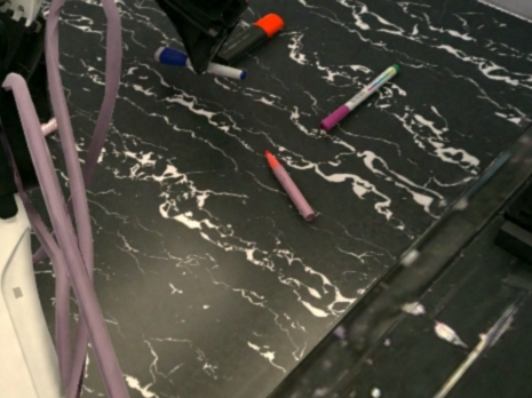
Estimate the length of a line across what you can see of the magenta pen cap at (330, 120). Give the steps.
Physical size ≈ 4.0 cm
Edge pixels: (321, 129), (347, 106)
Size in the image = sqrt((347 - 321)^2 + (129 - 106)^2) = 35 px
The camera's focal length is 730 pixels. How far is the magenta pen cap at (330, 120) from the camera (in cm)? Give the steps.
Distance = focal length * physical size / size in the image = 730 * 4.0 / 35 = 83.4 cm
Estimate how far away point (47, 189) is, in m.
0.247
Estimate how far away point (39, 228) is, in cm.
39.2
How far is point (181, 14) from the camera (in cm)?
76.1
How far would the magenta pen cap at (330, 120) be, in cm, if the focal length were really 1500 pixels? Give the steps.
Distance = focal length * physical size / size in the image = 1500 * 4.0 / 35 = 171.4 cm
